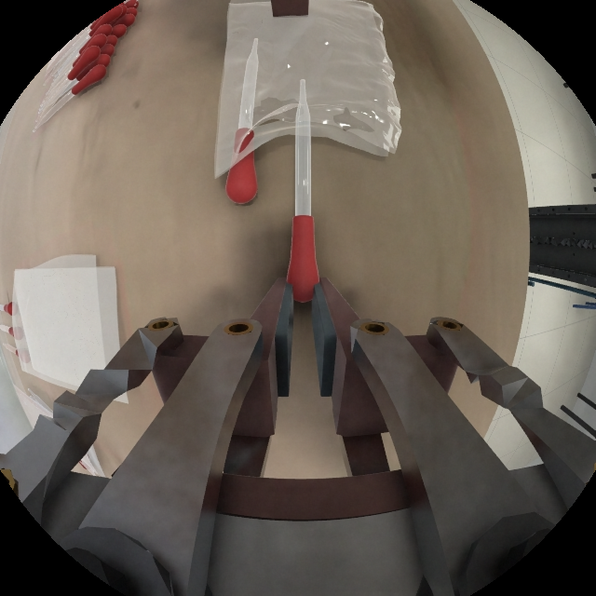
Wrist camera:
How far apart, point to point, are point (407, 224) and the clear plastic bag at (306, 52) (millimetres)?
109
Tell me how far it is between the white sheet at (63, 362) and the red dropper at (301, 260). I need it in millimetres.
190
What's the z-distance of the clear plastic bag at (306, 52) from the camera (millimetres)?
75
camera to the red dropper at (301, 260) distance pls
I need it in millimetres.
100
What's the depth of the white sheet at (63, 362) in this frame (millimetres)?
111
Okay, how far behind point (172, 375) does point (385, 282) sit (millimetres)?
74
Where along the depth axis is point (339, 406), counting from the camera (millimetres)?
48
